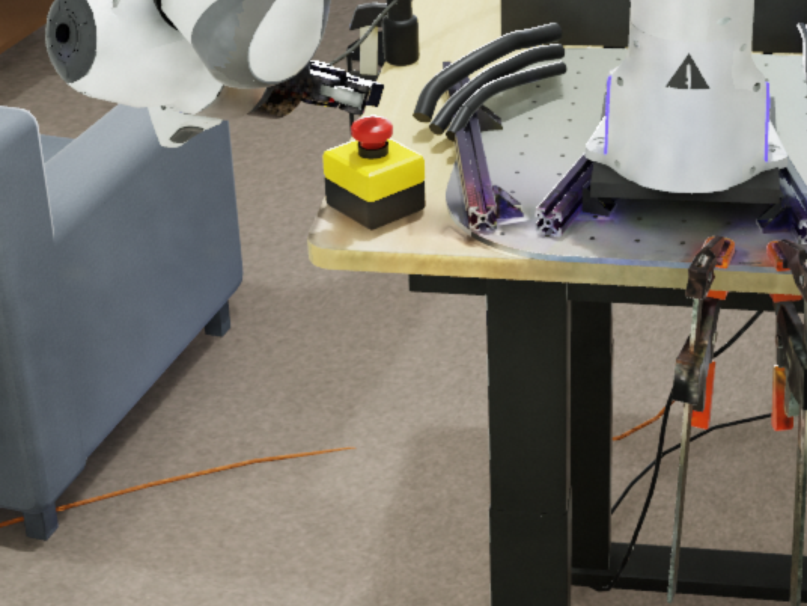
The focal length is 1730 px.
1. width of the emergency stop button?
I'd put it at 0.09 metres.
